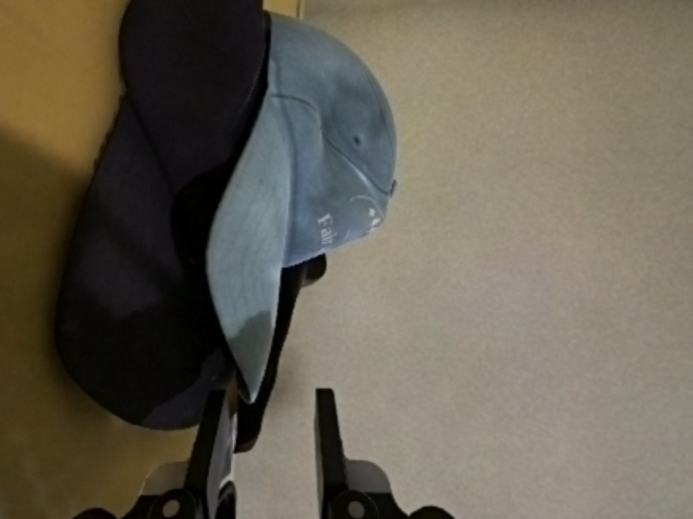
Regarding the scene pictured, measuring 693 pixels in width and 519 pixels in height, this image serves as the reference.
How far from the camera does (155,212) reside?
136 millimetres

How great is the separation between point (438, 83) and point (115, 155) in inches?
19.57

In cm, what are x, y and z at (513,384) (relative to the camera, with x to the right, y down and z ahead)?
(20.7, 15.9, 50.6)

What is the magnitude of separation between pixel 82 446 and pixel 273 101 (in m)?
0.175

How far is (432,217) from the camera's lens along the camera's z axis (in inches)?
20.10

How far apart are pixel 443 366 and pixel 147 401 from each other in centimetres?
44.0

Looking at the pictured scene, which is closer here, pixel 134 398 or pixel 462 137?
pixel 134 398

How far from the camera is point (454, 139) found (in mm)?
508

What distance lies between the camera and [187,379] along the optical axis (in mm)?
147

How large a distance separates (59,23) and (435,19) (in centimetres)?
54.4

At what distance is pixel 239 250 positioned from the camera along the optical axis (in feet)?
0.420

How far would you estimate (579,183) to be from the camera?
501 millimetres

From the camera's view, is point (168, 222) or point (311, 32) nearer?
point (168, 222)

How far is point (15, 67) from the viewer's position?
0.275 ft

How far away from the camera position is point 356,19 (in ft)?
1.689

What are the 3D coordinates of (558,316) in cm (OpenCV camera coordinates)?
(26.1, 6.9, 50.3)

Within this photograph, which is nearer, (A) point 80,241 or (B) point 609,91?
(A) point 80,241
